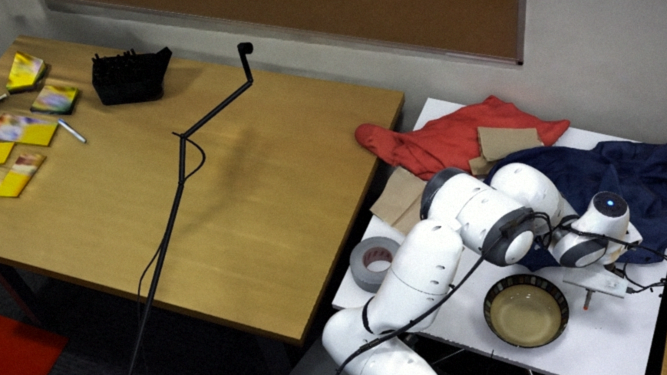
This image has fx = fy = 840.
the bowl at (529, 314) observed depth (meters): 2.06
range to the black pen caddy at (151, 63) (meters): 2.61
viewer distance to the brown paper bag at (499, 146) (meters): 2.32
est. distance the black pen caddy at (151, 63) to the bowl at (529, 314) (meters): 1.38
pixel (615, 200) distance from lens (meters): 1.74
how much farther pixel (444, 345) is than pixel (391, 131) (meters): 0.41
